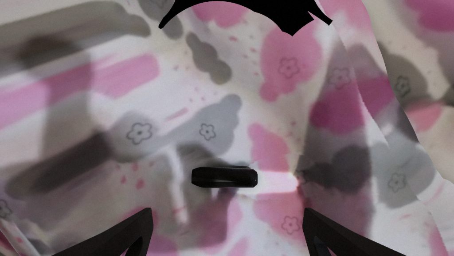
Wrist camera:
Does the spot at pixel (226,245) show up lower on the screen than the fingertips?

Yes.

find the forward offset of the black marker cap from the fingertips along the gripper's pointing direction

1.6 inches.

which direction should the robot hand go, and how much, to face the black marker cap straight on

0.5 inches to the left, then 0.0 inches up.

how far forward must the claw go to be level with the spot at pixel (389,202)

1.2 inches.

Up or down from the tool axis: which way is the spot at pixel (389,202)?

Down.

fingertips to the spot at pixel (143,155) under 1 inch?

No.

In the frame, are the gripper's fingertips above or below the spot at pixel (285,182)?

Below.

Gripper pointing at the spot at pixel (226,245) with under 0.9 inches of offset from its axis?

No.

